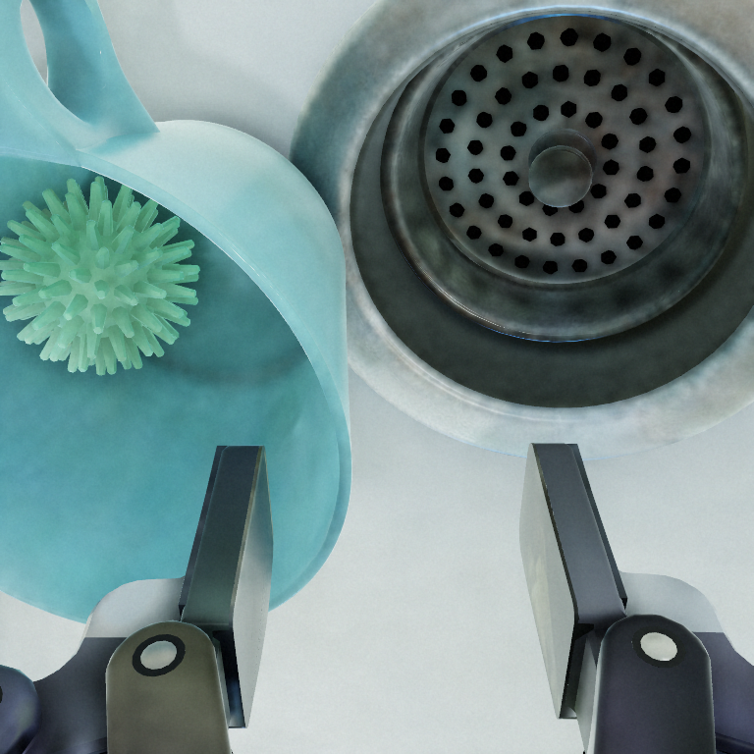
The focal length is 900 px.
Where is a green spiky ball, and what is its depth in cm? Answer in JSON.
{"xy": [110, 296], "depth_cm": 17.4}
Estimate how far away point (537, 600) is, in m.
0.133
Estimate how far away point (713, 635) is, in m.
0.109
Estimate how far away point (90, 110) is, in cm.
13.9
